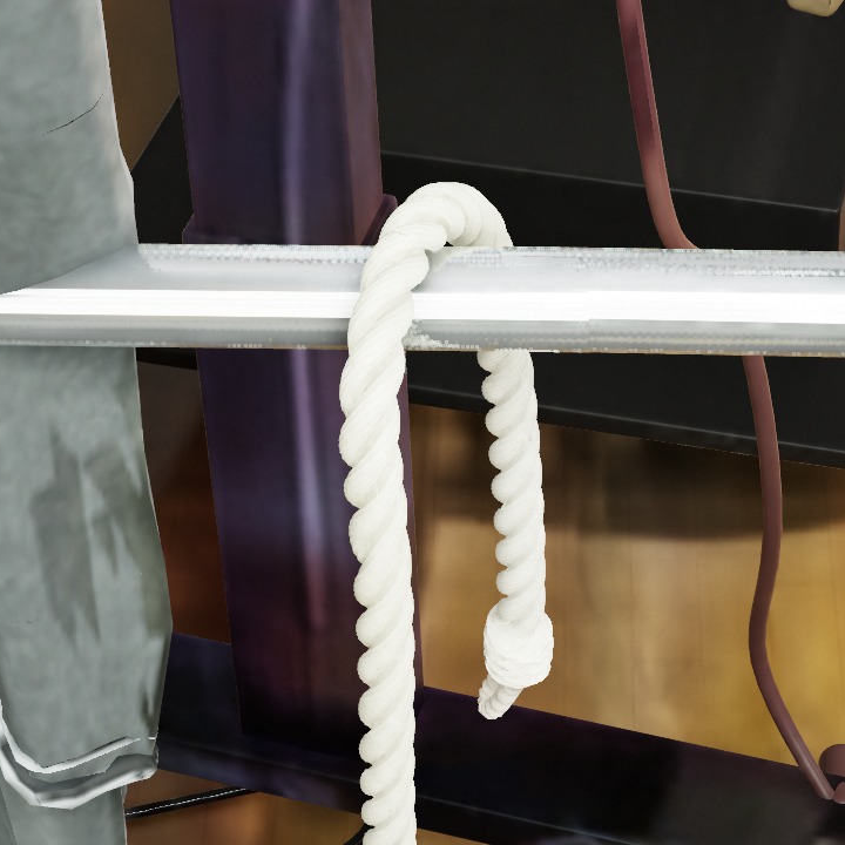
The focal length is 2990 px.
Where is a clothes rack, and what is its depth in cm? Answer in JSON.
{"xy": [581, 296], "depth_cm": 60.7}
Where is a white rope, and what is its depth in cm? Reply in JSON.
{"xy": [386, 715], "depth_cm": 65.3}
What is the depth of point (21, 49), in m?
0.538
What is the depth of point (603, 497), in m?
1.789
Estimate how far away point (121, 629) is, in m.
0.707
